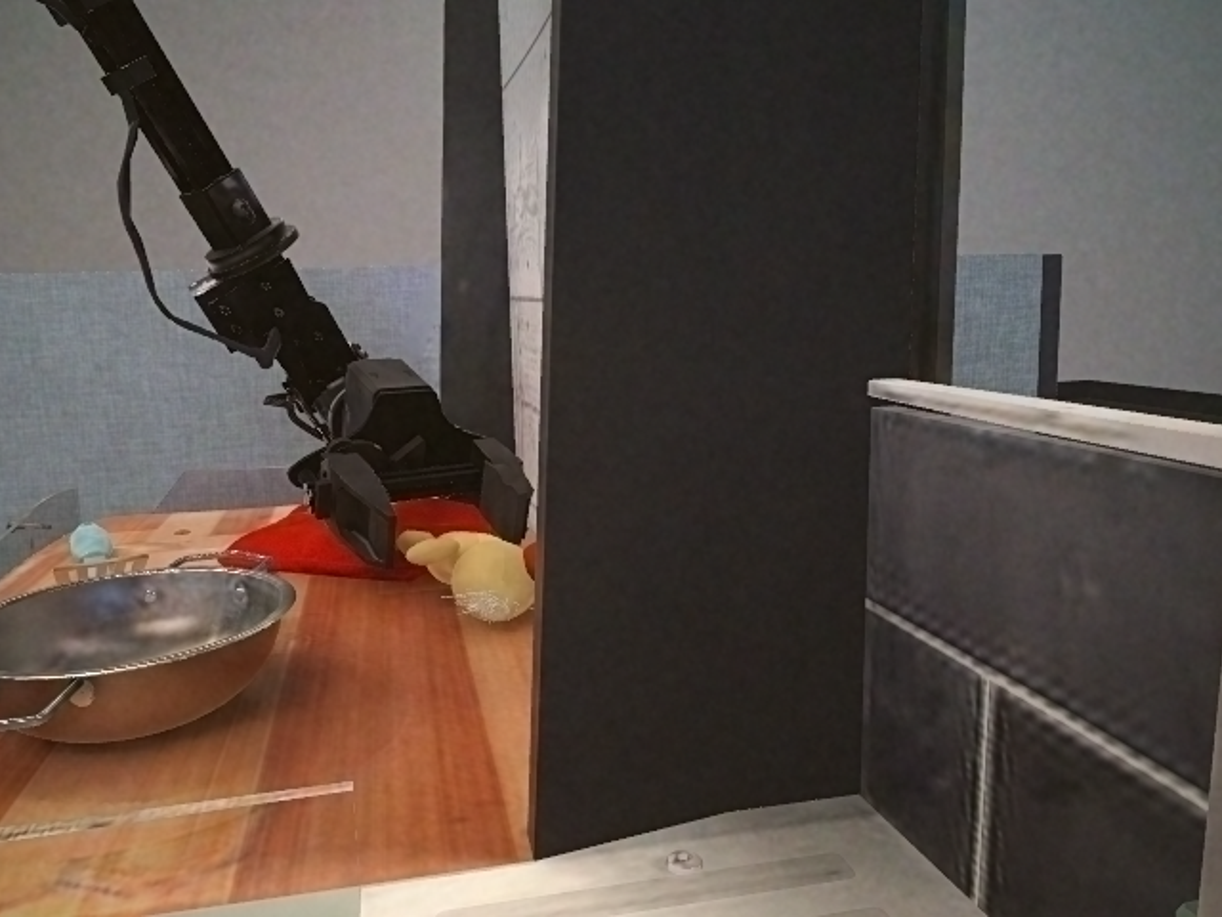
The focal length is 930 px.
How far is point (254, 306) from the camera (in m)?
0.46
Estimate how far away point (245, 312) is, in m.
0.45
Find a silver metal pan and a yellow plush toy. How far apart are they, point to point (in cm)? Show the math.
Silver metal pan: at (63, 637), depth: about 30.2 cm
Yellow plush toy: at (497, 572), depth: about 33.8 cm
Gap in the image plane: about 13.8 cm
Depth gap = 33.8 - 30.2 = 3.6 cm
Distance = sqrt(gap in the image plane^2 + depth gap^2) = sqrt(13.8^2 + 3.6^2) = 14.3 cm
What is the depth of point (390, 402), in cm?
40.3
